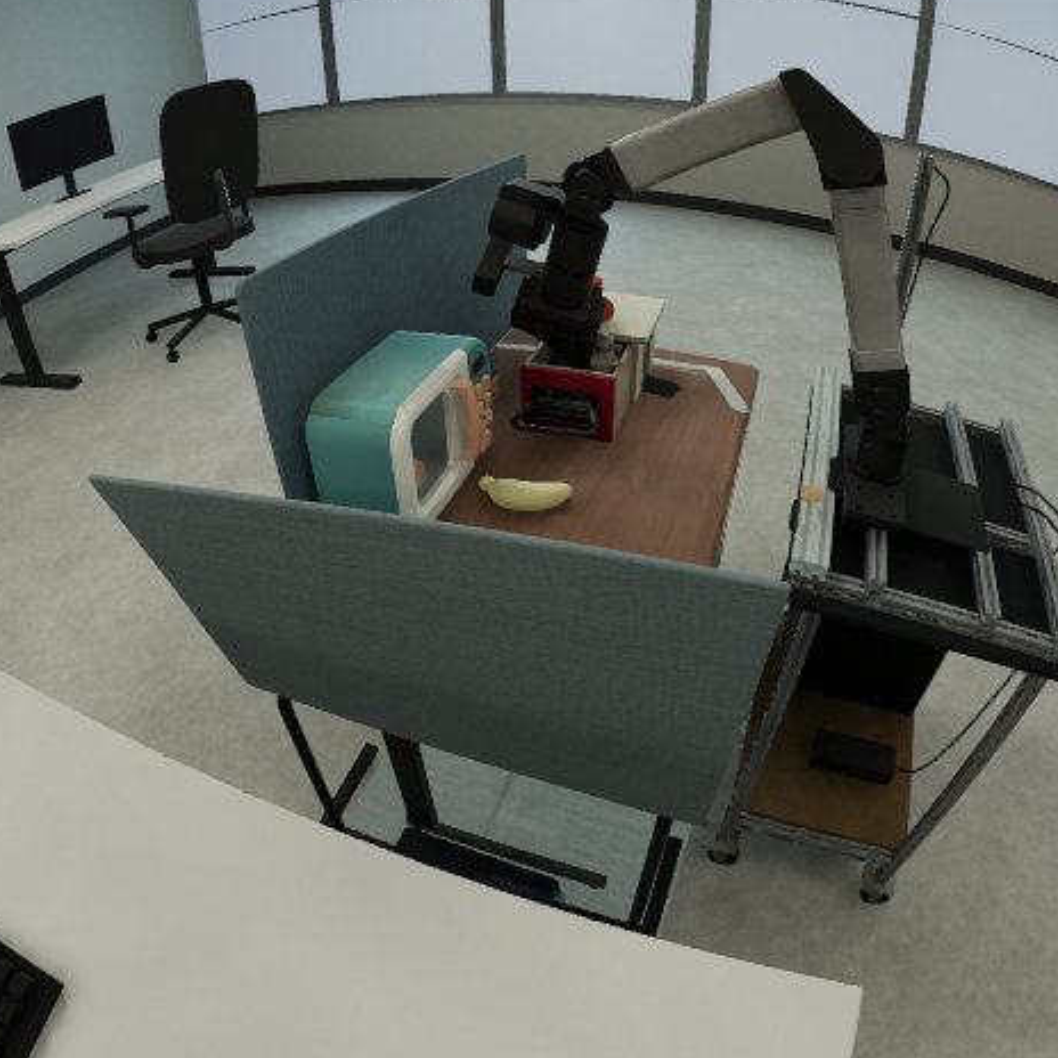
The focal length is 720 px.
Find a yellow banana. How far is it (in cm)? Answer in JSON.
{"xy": [534, 493], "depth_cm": 72.6}
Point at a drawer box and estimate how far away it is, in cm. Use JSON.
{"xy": [632, 313], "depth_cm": 88.4}
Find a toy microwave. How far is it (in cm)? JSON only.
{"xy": [379, 457], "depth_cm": 62.7}
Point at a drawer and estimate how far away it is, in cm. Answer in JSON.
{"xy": [550, 400], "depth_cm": 81.6}
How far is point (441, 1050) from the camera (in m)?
0.335
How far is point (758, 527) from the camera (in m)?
1.777
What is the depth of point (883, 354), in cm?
64.0
